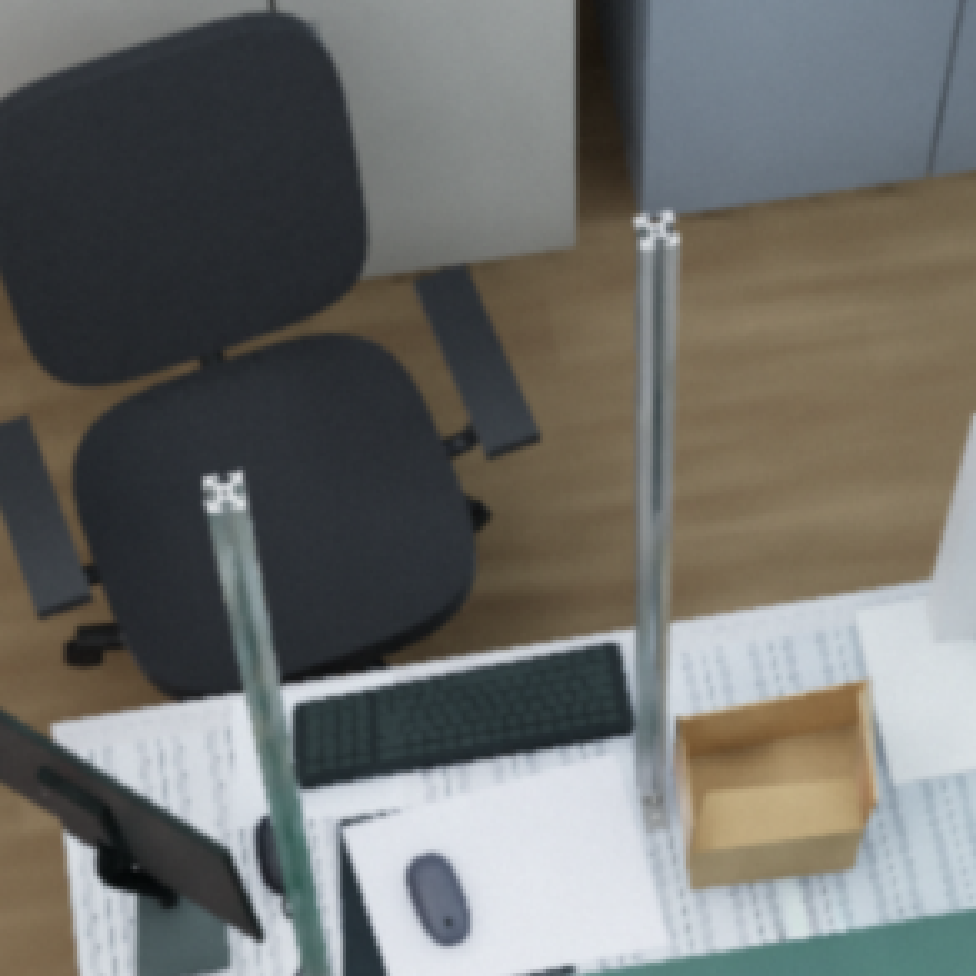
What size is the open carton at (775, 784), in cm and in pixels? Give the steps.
True size: about 22.0 cm
Edges: (676, 797), (875, 772)
Size in pixels = sqrt((875 - 676)^2 + (797 - 772)^2) = 201 px
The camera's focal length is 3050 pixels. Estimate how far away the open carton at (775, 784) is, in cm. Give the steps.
Depth = focal length * true size / size in pixels = 3050 * 22.0 / 201 = 333.8 cm
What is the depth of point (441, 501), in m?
3.964
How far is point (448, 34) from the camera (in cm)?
406.9
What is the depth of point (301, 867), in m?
3.027
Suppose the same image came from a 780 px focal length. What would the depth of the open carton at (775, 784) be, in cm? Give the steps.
Depth = focal length * true size / size in pixels = 780 * 22.0 / 201 = 85.4 cm
